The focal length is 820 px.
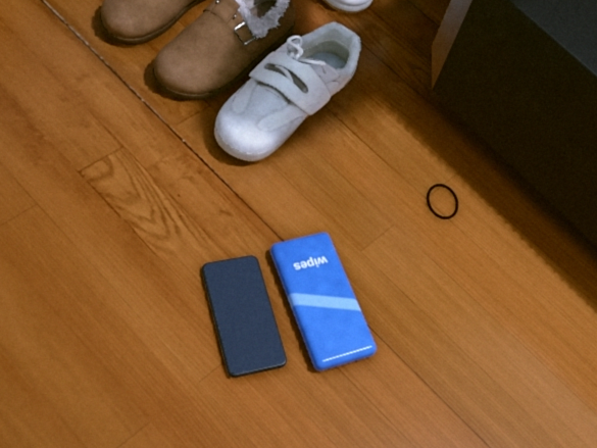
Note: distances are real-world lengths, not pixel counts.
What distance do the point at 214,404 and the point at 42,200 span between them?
331 mm

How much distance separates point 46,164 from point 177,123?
0.18 metres

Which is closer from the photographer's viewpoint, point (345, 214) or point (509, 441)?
point (509, 441)

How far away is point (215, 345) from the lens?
0.94 meters

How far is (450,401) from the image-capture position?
954 mm

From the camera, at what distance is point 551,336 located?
1.02m

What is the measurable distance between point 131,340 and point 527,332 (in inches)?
19.06

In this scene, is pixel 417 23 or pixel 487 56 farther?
pixel 417 23

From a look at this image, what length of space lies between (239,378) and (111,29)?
52.2cm

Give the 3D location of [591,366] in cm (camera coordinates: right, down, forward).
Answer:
(36.6, 17.8, 100.9)

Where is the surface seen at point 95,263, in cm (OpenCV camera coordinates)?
(-23.9, 4.7, 97.5)

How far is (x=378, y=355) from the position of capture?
0.97 metres

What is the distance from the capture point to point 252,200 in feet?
3.47

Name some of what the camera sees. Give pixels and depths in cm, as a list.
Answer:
- white sneaker (316,57): 118.5 cm
- tan shoe (202,71): 110.6 cm
- phone (258,332): 95.2 cm

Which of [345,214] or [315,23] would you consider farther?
[315,23]

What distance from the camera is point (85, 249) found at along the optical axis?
98.3cm

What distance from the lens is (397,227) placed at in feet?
3.52

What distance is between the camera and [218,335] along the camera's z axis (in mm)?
943
